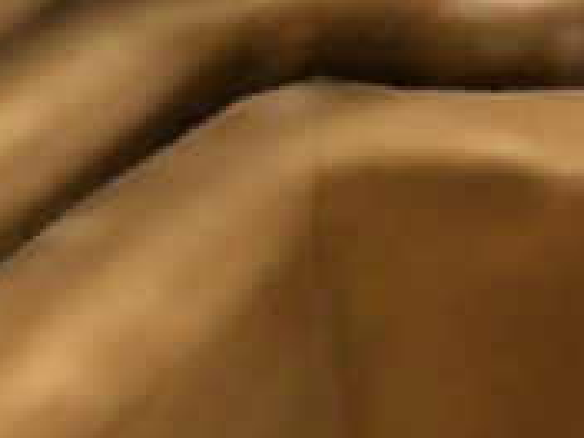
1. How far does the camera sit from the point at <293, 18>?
17.1in
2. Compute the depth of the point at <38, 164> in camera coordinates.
17.0in
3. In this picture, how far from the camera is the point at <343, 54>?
17.3in
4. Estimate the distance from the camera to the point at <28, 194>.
17.0in
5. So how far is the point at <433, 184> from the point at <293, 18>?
0.8in
